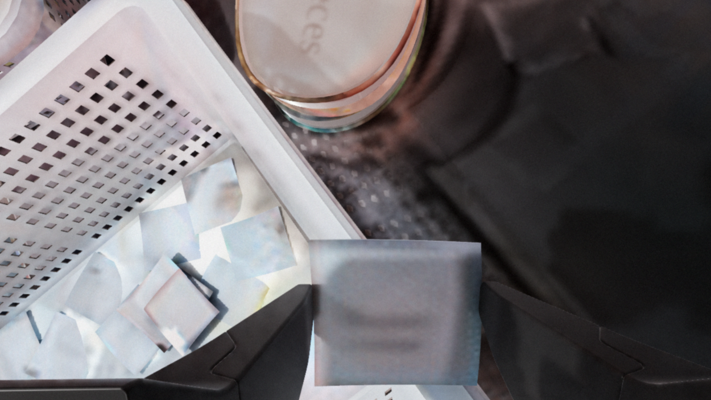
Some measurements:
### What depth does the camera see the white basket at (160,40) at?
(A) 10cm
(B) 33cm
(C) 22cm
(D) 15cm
C

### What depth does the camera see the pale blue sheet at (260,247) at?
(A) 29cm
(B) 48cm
A

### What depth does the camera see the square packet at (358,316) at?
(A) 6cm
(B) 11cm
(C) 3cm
B

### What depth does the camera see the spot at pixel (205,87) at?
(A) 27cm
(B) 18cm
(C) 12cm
B

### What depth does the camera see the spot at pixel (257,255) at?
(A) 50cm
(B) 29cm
B

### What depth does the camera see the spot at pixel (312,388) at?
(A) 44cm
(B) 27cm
B

